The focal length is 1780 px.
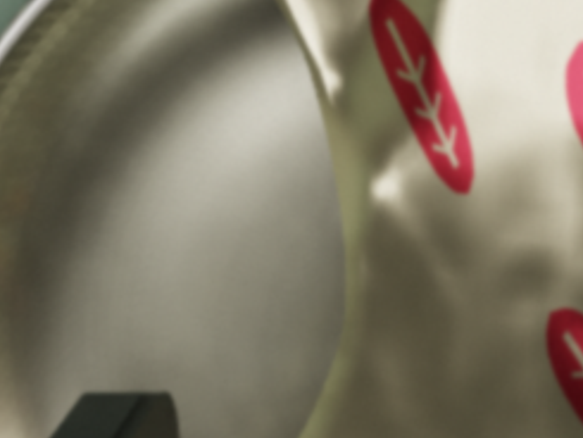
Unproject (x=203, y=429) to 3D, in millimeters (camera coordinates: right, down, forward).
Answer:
(-12, 28, 243)

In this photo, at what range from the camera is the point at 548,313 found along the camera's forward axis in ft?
0.65

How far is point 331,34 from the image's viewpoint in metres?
0.20

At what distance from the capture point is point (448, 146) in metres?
0.20

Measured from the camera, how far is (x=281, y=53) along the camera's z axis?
0.23m

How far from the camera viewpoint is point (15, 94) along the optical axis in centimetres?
22.6

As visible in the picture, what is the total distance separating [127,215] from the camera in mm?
236

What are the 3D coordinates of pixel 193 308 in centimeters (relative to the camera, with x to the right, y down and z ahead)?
(-1.3, 1.2, 23.8)

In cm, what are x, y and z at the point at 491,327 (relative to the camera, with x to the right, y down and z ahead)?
(2.2, 1.2, 20.0)

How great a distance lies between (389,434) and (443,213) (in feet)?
0.09

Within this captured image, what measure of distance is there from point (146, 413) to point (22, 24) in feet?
0.28

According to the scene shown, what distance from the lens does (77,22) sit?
22.3cm

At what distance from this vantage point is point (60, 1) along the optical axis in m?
0.22

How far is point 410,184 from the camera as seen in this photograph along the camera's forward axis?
0.651 feet
